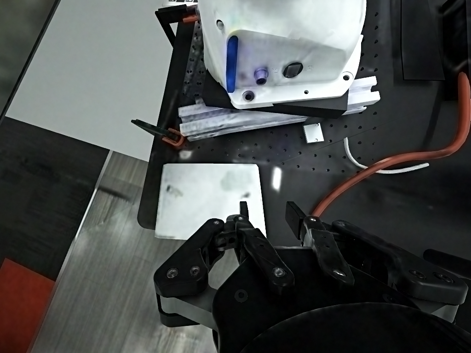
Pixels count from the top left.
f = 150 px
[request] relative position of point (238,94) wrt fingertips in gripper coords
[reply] Left: 0.030 m, up: 0.138 m, forward: 0.081 m.
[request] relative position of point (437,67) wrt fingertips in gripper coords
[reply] Right: 0.313 m, up: 0.198 m, forward: 0.147 m.
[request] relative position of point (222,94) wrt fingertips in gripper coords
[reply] Left: 0.053 m, up: 0.140 m, forward: 0.089 m.
